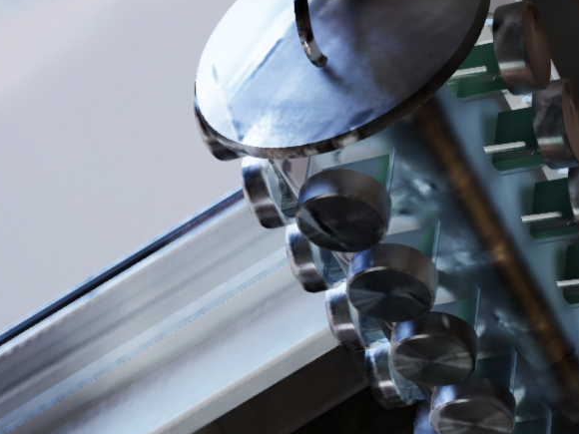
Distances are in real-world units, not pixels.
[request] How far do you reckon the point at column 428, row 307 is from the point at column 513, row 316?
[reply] ~8.6 cm
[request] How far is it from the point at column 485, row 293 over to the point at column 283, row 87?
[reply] ~17.0 cm
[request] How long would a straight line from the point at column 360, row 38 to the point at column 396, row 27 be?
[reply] ~1.9 cm
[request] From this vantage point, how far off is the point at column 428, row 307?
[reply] ~105.0 cm
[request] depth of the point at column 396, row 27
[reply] ~102.3 cm
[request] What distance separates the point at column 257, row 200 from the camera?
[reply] ~112.7 cm
